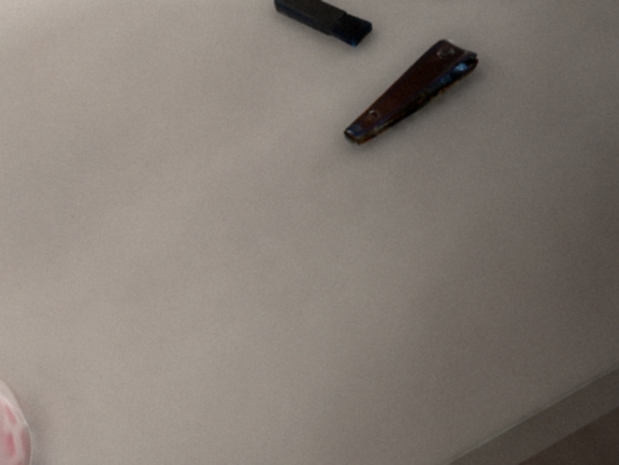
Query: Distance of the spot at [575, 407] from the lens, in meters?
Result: About 0.171 metres from the camera.
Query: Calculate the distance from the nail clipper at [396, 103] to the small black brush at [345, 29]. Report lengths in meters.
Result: Around 0.052 metres.
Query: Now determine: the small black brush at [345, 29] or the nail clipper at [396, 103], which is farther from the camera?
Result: The small black brush, I'd say.
